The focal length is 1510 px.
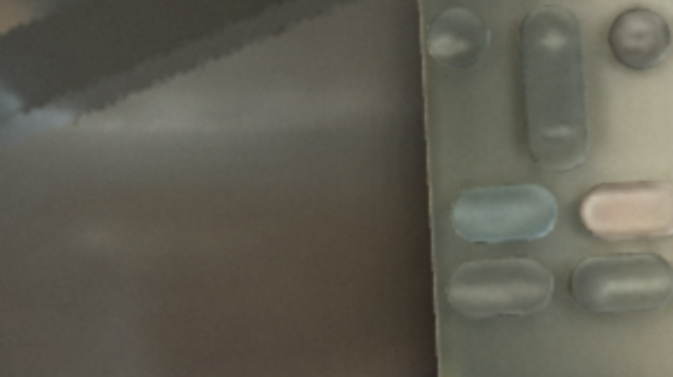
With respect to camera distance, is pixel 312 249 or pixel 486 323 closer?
pixel 486 323

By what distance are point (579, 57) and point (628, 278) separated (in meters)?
0.029

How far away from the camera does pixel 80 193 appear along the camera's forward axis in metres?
0.213

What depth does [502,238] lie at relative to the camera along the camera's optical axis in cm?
18.5

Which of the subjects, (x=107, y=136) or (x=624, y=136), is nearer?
(x=624, y=136)

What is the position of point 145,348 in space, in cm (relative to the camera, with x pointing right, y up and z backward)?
(-2.6, -2.2, -20.7)

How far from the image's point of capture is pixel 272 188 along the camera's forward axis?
0.210 meters

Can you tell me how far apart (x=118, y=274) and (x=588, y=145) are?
6.8 cm

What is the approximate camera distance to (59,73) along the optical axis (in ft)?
0.712

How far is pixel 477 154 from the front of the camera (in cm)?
18.8

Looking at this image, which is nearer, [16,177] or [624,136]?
[624,136]

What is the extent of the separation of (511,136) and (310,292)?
0.123 ft

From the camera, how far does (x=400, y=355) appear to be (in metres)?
0.204

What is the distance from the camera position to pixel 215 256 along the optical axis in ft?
0.686

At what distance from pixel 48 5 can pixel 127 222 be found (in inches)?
1.34

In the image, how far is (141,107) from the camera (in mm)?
215

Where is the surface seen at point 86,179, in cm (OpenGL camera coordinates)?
(-3.4, 0.1, -21.3)

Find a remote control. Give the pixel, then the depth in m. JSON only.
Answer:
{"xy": [592, 41], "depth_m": 0.190}
